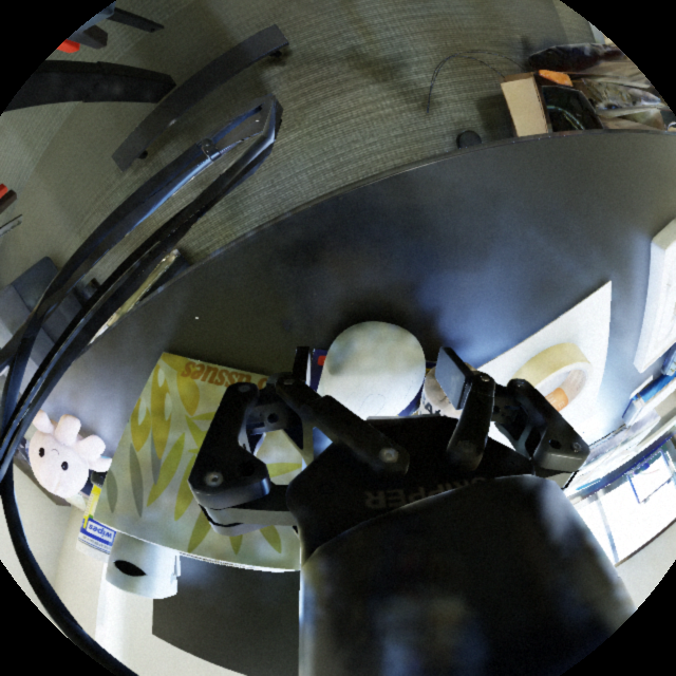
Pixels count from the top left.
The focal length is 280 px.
Guess how far the pale tape roll near (x=558, y=362) is from the lens.
Options: 67 cm | 131 cm | 34 cm | 17 cm

17 cm

Guess how far pixel (x=440, y=69) is from the lens.
Options: 34 cm | 49 cm | 69 cm

49 cm

Guess how far pixel (x=574, y=174) is from the lens.
Options: 21 cm | 10 cm

10 cm

